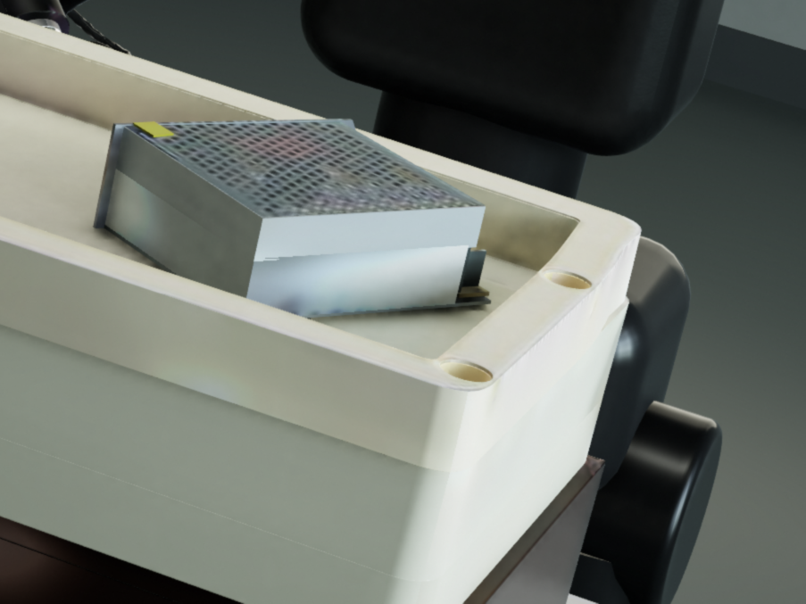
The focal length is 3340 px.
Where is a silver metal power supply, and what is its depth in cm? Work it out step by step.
Location: (361, 204)
Edges: (93, 221), (483, 215)
Span in pixels = sqrt((483 - 93)**2 + (221 - 215)**2) = 390 px
True span ~ 14.7 cm
Depth = focal length * true span / span in pixels = 3340 * 14.7 / 390 = 125.9 cm
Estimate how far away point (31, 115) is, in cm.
137.7
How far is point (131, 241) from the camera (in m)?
1.25
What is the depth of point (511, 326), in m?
1.19
